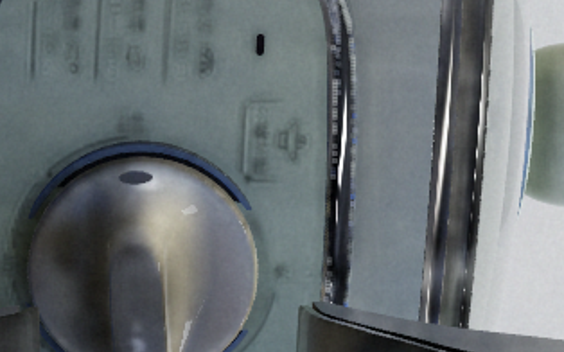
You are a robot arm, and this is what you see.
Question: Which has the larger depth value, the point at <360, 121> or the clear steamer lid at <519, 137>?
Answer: the clear steamer lid at <519, 137>

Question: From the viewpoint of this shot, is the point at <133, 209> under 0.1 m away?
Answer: nope

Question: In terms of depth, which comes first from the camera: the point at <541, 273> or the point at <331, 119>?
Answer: the point at <331, 119>

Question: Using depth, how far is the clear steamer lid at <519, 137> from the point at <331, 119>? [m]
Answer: approx. 0.057 m

